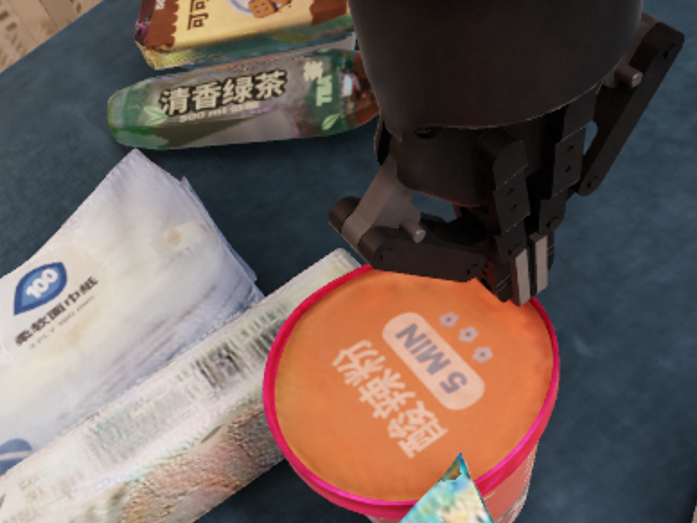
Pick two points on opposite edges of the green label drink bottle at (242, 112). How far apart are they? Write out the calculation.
True size ≈ 5.3 cm
Edge pixels: (234, 63), (247, 141)
Size in pixels = sqrt((247 - 234)^2 + (141 - 63)^2) = 79 px
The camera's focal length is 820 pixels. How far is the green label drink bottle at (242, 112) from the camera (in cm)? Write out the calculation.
Depth = focal length * true size / size in pixels = 820 * 5.3 / 79 = 55.0 cm
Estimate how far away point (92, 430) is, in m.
0.431
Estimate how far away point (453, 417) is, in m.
0.324
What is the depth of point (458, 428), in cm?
32.1
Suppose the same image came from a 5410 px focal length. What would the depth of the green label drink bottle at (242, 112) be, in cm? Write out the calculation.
Depth = focal length * true size / size in pixels = 5410 * 5.3 / 79 = 362.9 cm
